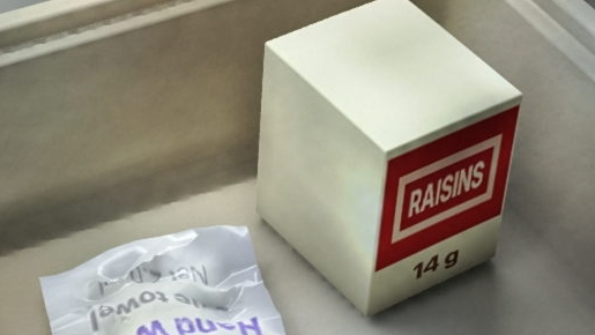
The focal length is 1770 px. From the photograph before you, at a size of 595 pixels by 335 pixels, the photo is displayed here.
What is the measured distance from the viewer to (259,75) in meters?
0.344

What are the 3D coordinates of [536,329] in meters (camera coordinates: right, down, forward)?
(0.042, 0.029, 0.315)

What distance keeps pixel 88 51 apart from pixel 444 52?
0.217 feet

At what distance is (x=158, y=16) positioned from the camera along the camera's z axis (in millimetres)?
332

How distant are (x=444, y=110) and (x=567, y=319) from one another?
48 mm

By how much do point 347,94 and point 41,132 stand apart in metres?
0.061

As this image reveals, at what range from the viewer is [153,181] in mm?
338

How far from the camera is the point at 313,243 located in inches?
12.56

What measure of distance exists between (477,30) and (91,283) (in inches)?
3.63

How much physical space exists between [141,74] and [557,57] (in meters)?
0.077

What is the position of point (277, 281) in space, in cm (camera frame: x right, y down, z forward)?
(-0.4, 2.1, 32.1)

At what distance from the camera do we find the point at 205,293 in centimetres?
30.9

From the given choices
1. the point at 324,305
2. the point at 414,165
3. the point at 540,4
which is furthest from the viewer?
the point at 540,4

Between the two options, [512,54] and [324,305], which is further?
[512,54]

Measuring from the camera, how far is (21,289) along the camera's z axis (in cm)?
31.6

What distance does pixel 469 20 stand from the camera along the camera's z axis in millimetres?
347

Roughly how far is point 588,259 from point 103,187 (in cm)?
9.1

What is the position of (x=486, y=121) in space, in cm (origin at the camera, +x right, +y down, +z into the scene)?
(3.2, -0.8, 30.1)

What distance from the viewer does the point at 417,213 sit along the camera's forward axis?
0.304 m

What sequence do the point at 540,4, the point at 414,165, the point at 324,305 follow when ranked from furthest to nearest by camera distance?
the point at 540,4 > the point at 324,305 > the point at 414,165

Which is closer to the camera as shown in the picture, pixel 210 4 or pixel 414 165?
pixel 414 165

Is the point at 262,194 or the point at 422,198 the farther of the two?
the point at 262,194

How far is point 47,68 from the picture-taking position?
0.323 metres
